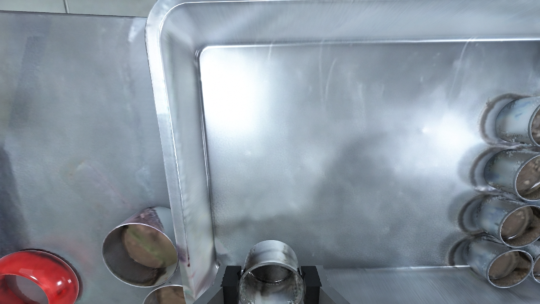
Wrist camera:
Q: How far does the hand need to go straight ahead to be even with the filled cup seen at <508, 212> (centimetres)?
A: 3.3 cm.
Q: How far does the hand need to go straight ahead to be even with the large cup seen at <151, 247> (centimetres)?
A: 4.4 cm.
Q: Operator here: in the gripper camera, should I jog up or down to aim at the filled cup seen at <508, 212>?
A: Up.
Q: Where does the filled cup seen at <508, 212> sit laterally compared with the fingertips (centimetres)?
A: Right by 20.6 cm.
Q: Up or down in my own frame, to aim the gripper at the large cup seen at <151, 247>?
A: Down.
